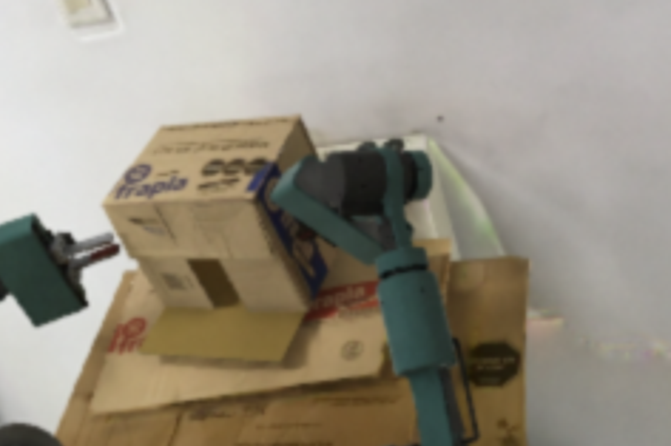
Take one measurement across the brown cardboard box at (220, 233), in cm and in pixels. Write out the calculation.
Physical span ≈ 33.5 cm
Edges: (197, 122), (248, 360)
Span in pixels = √((248 − 197)² + (360 − 122)²) = 243 px
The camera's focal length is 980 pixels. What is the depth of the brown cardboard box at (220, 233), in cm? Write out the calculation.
Depth = focal length × physical span / span in pixels = 980 × 33.5 / 243 = 135.1 cm
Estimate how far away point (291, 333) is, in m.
1.25
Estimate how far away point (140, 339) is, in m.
1.39
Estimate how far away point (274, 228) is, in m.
1.20
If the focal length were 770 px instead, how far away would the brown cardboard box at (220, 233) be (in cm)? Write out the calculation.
Depth = focal length × physical span / span in pixels = 770 × 33.5 / 243 = 106.2 cm
